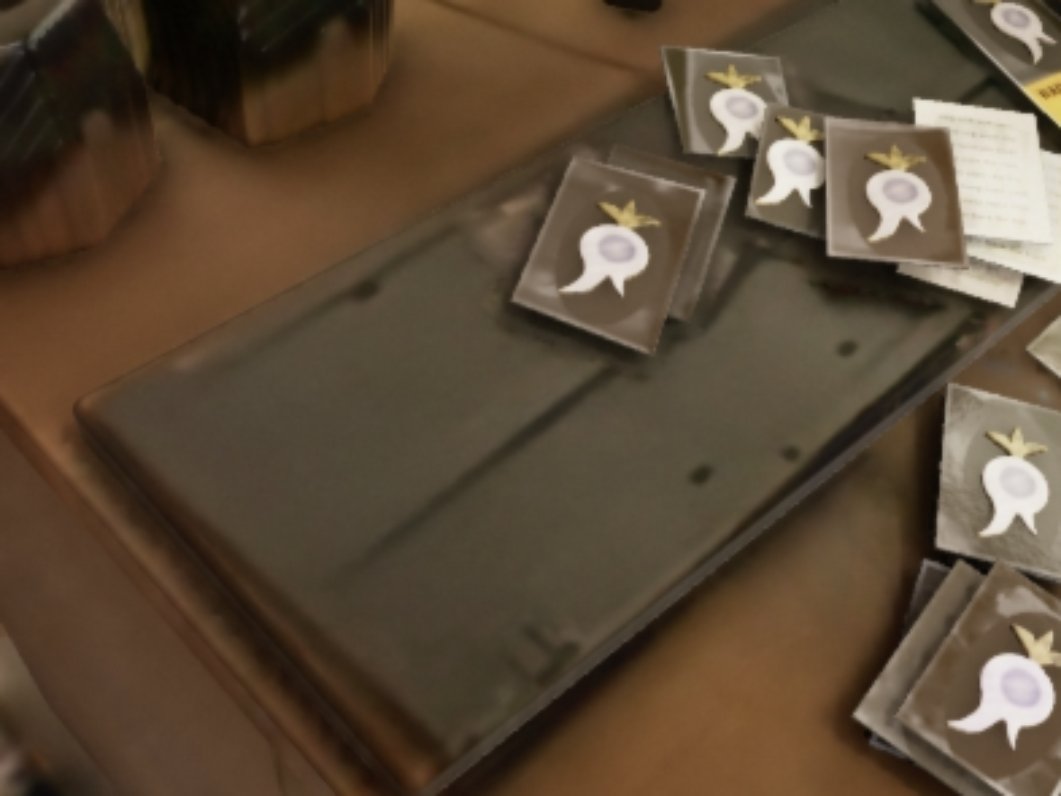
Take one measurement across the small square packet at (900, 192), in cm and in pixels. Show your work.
True size ≈ 3.9 cm
Opposite edges: (826, 192), (958, 192)
Size in the image = 958 − 826 = 132 px
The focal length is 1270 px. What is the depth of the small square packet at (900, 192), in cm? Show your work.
Depth = focal length × true size / size in the image = 1270 × 3.9 / 132 = 37.5 cm
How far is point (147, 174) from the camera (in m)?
0.356
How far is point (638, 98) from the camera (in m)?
0.421
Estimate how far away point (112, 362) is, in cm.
32.8
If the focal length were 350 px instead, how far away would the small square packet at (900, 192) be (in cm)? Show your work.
Depth = focal length × true size / size in the image = 350 × 3.9 / 132 = 10.3 cm
